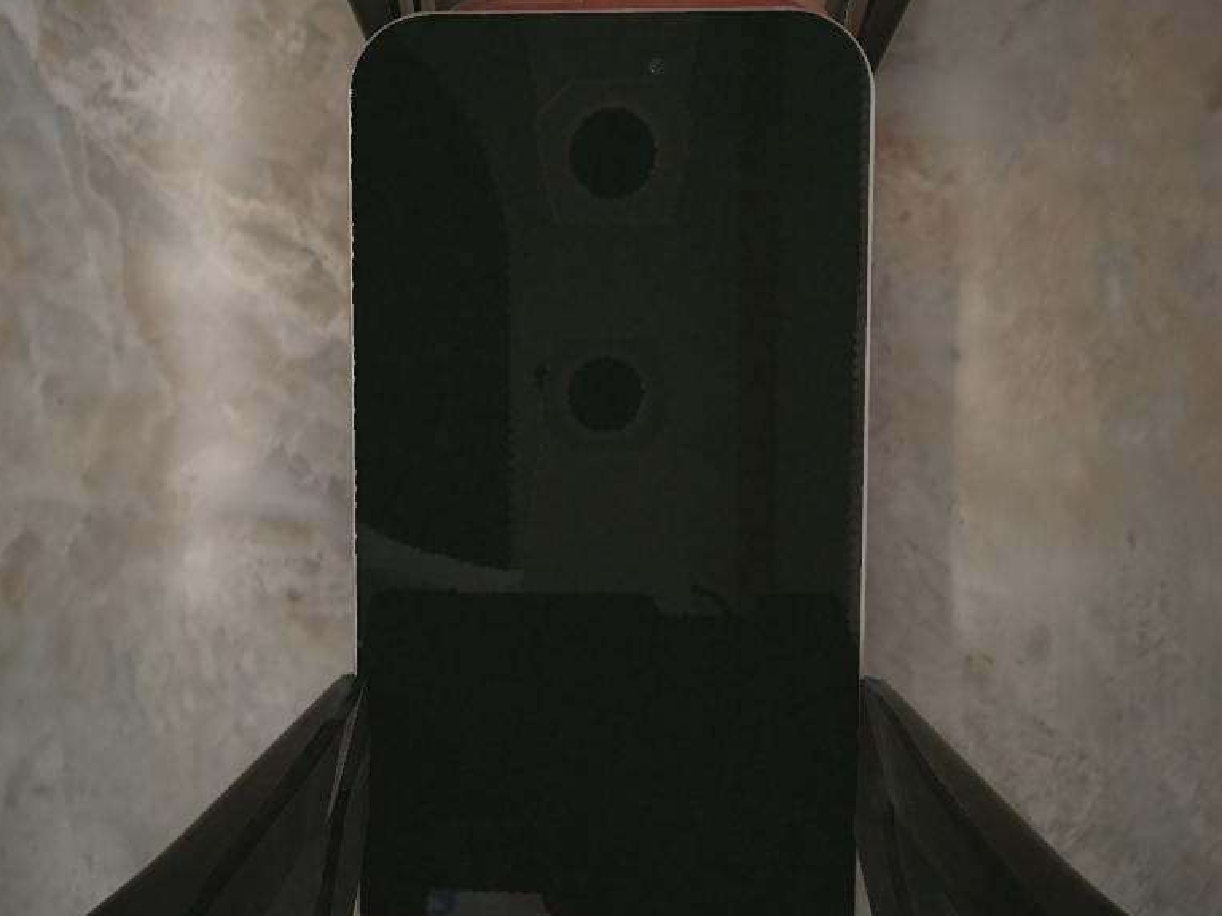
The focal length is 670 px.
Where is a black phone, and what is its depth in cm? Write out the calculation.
Location: (555, 335)
Opposite edges: (350, 467), (867, 467)
Size in pixels = 867 - 350 = 517 px
Real size ≈ 7.2 cm
Depth = focal length × real size / size in pixels = 670 × 7.2 / 517 = 9.3 cm
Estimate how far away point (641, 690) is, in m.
0.095
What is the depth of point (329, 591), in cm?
13.8
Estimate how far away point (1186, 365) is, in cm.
13.0
